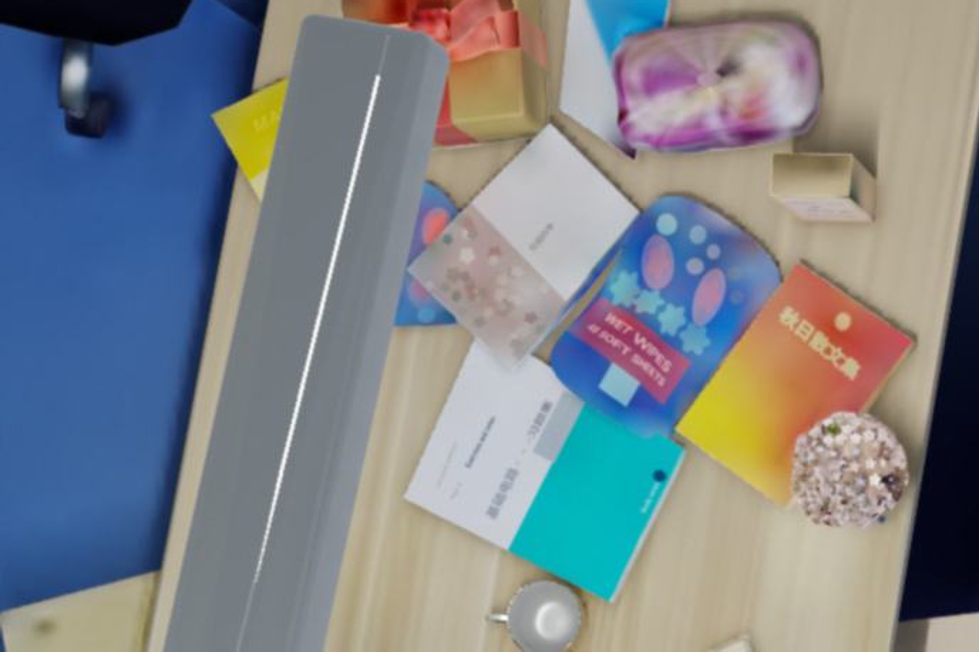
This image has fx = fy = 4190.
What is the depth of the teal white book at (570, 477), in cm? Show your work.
True size ≈ 26.3 cm
Opposite edges: (441, 413), (654, 520)
Size in pixels = √((654 - 441)² + (520 - 413)²) = 238 px
Distance from the camera = focal length × true size / size in pixels = 4190 × 26.3 / 238 = 463.0 cm
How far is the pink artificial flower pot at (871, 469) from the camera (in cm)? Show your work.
True size ≈ 11.9 cm
Opposite edges: (792, 464), (908, 474)
Size in pixels = √((908 - 792)² + (474 - 464)²) = 116 px
Distance from the camera = focal length × true size / size in pixels = 4190 × 11.9 / 116 = 429.8 cm
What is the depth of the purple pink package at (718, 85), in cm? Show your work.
True size ≈ 21.8 cm
Opposite edges: (617, 97), (819, 75)
Size in pixels = √((819 - 617)² + (97 - 75)²) = 203 px
Distance from the camera = focal length × true size / size in pixels = 4190 × 21.8 / 203 = 450.0 cm
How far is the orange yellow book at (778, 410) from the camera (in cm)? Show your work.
True size ≈ 22.1 cm
Opposite edges: (733, 472), (857, 303)
Size in pixels = √((857 - 733)² + (472 - 303)²) = 210 px
Distance from the camera = focal length × true size / size in pixels = 4190 × 22.1 / 210 = 440.9 cm
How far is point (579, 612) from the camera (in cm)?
439.4
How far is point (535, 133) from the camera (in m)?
4.52
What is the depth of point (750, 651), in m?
4.38
